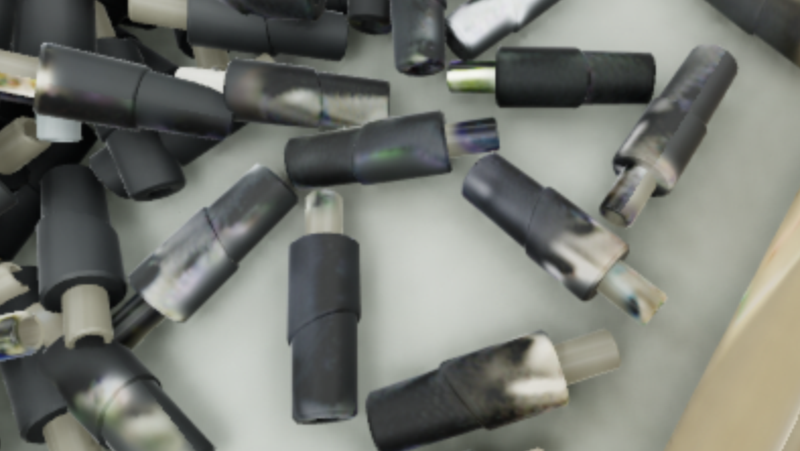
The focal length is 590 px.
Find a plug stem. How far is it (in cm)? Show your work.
Pixel: (202, 106)
Edges: (92, 123), (103, 55)
Size in pixels = √((103 − 92)² + (123 − 55)²) = 69 px
True size ≈ 1.7 cm
Depth = focal length × true size / size in pixels = 590 × 1.7 / 69 = 14.5 cm
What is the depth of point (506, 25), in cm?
17.6
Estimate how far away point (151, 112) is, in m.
0.15
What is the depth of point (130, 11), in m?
0.16
